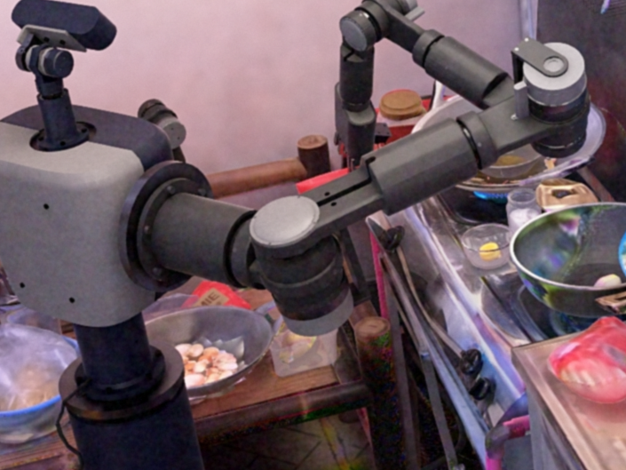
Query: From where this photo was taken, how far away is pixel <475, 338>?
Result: The depth is 2.35 meters.
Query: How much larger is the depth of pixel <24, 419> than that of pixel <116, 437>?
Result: The gap is 0.62 meters.
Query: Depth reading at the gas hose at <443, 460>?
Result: I'd say 2.77 meters.
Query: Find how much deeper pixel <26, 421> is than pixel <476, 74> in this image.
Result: Looks like 0.85 meters.
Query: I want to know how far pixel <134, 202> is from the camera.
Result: About 1.98 meters from the camera.
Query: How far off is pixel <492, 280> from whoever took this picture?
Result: I'd estimate 2.43 meters.
